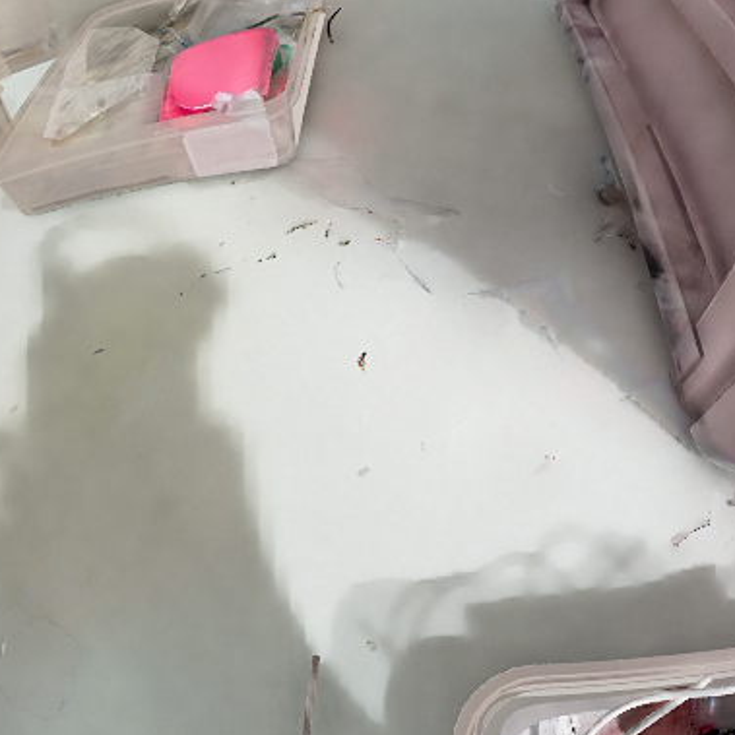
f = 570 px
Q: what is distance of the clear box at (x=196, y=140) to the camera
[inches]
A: 7.5 in
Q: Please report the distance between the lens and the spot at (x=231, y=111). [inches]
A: 7.5 in
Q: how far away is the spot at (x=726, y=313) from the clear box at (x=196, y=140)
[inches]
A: 7.1 in
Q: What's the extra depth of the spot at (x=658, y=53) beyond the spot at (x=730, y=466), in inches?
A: 2.2 in
